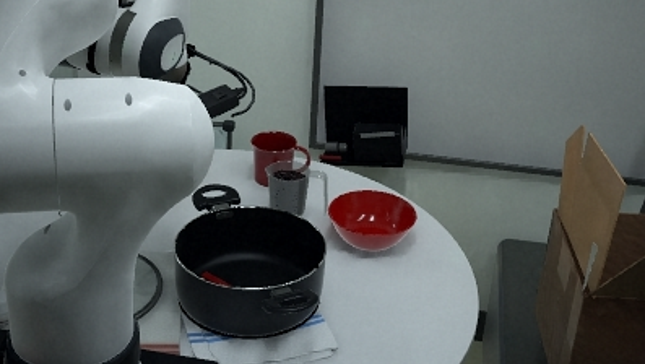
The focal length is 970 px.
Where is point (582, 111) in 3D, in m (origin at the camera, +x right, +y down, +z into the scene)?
(0.627, -0.170, 2.335)

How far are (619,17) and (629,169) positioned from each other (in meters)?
0.396

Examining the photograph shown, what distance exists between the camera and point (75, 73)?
7.394 feet

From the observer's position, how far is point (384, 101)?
2.386 meters

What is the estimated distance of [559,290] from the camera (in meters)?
1.754

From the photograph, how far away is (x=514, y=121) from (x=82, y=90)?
68.23 inches

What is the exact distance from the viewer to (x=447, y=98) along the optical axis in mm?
2370

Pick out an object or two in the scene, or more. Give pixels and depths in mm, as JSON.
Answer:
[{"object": "red bowl", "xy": [379, 226], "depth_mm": 1800}, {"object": "black pot", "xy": [255, 260], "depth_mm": 1665}, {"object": "white towel", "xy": [303, 345], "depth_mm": 1480}, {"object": "clear measuring cup", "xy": [294, 194], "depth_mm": 1783}]

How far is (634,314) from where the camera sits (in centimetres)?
160.4

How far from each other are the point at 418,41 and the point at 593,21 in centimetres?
40.6

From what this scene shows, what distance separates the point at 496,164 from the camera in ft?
7.967

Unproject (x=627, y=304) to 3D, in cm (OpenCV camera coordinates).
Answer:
(50.1, 20.1, 159.5)

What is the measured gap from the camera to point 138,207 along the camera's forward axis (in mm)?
789

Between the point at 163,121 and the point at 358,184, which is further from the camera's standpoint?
the point at 358,184

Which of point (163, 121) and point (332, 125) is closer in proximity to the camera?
point (163, 121)

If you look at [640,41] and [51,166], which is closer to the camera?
[51,166]

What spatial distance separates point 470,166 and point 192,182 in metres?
1.713

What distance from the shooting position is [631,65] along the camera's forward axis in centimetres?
226.4
